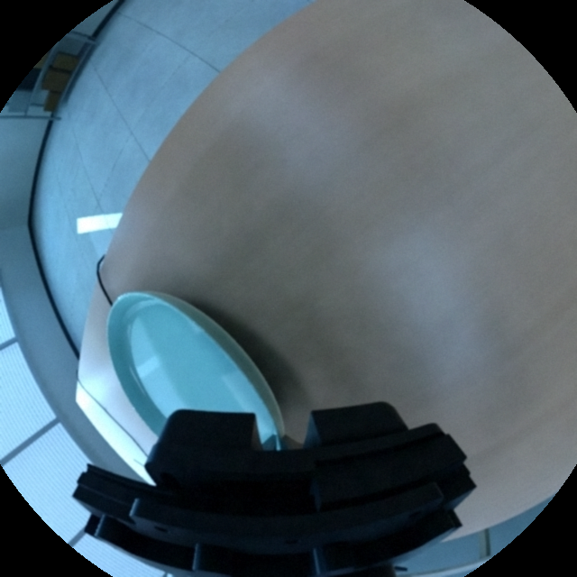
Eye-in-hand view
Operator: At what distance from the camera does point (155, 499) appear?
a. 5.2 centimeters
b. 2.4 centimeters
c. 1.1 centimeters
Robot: b. 2.4 centimeters
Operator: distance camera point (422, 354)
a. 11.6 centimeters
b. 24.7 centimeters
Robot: a. 11.6 centimeters
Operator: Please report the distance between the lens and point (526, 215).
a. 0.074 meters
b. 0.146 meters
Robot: a. 0.074 meters
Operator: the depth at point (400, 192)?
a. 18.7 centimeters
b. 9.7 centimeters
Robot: b. 9.7 centimeters
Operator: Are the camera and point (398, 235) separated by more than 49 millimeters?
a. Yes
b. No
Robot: a. Yes
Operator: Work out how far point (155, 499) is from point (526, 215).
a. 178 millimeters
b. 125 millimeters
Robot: a. 178 millimeters
